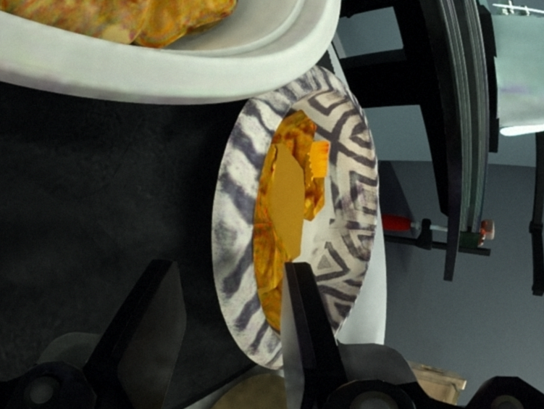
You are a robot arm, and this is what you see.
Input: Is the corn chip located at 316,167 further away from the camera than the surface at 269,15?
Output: Yep
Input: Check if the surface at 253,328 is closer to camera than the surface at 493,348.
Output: Yep
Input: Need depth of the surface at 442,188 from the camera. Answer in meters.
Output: 0.402 m
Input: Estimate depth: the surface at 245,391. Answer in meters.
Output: 0.133 m
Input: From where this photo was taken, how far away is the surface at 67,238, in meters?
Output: 0.074 m
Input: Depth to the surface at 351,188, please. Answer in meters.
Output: 0.192 m
